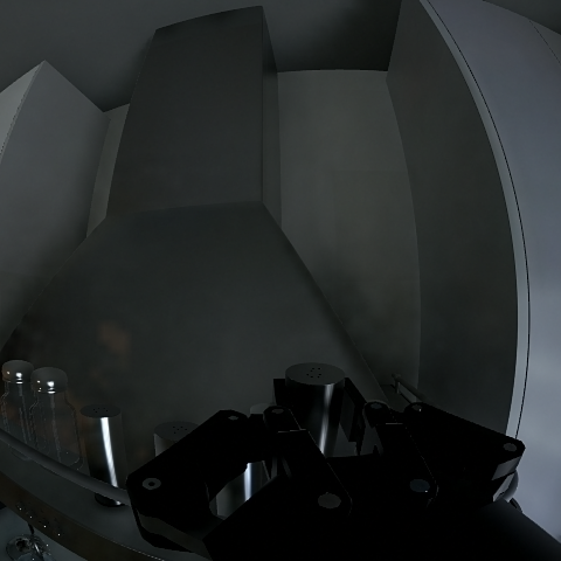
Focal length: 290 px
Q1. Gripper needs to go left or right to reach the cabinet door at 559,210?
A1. Right

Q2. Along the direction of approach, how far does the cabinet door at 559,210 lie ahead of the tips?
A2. About 71 mm

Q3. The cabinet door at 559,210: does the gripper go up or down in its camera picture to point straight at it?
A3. Up

